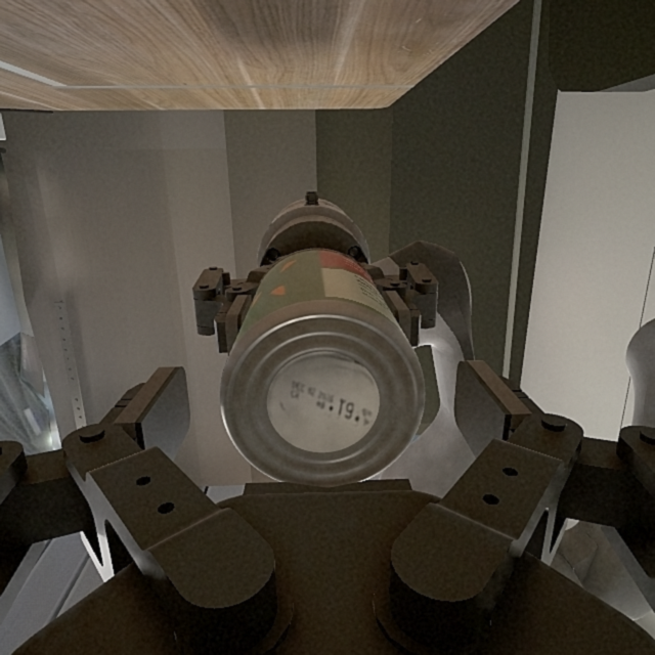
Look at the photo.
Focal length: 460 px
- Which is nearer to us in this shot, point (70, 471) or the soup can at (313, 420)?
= point (70, 471)
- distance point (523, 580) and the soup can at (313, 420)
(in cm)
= 8.7
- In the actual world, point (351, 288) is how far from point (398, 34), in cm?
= 34.0
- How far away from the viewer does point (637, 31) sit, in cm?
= 122.2
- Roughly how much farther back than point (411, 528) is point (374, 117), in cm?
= 181.8
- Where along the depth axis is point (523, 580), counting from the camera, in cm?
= 6.4
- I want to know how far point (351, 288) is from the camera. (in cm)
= 15.8
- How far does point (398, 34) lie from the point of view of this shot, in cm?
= 39.5
